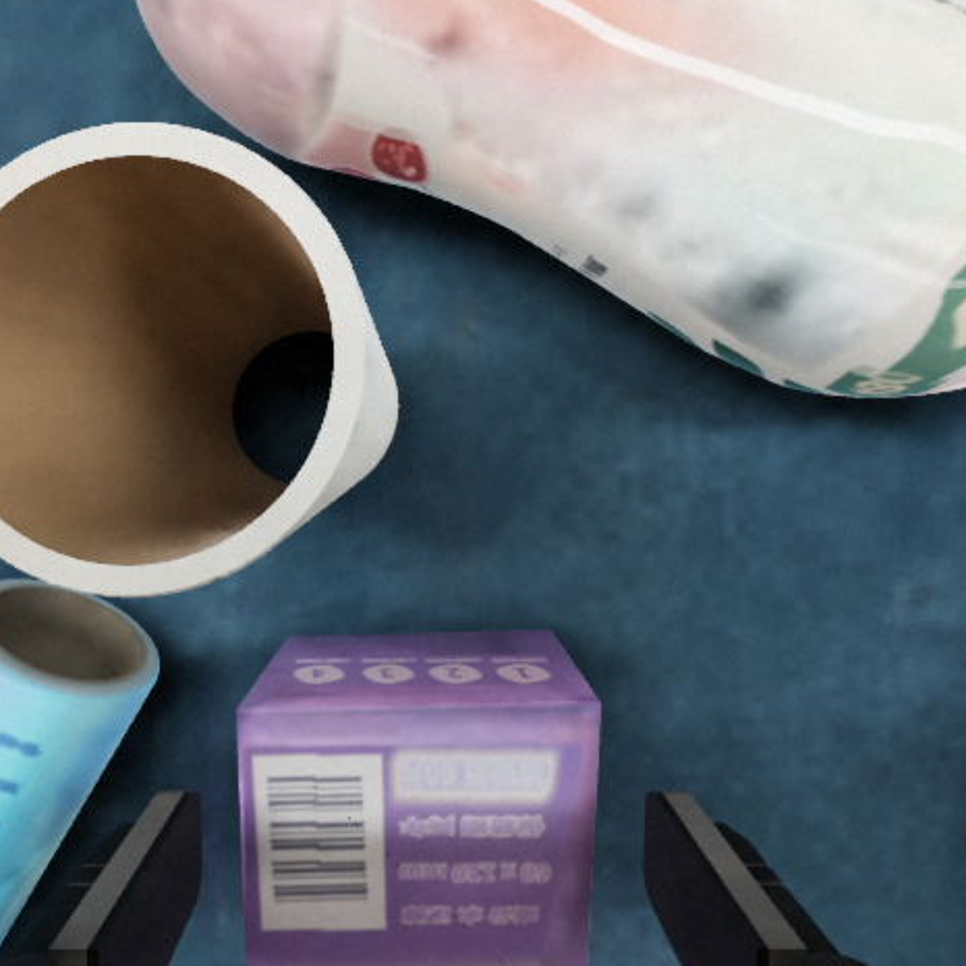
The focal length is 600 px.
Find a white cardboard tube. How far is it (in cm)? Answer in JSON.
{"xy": [168, 270], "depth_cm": 8.9}
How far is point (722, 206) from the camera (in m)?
0.098
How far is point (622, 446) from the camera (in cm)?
15.6
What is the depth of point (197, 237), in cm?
8.1
